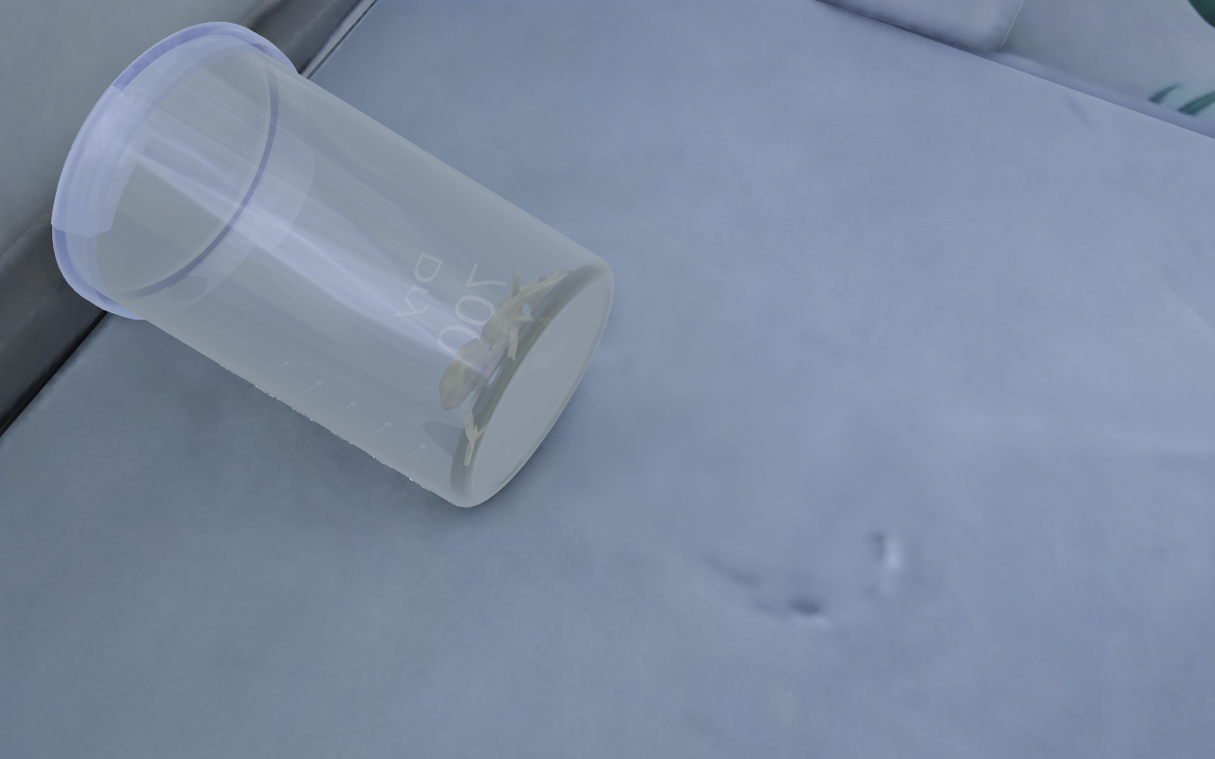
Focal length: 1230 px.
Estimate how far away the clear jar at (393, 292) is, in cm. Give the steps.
Physical span ~ 16.0 cm
Edge pixels: (86, 118), (572, 395)
Span in pixels = sqrt((572 - 86)**2 + (395 - 118)**2) = 559 px
Distance = focal length * physical span / span in pixels = 1230 * 16.0 / 559 = 35.2 cm
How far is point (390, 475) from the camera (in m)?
0.385
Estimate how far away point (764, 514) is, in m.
0.404
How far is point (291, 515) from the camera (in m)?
0.367
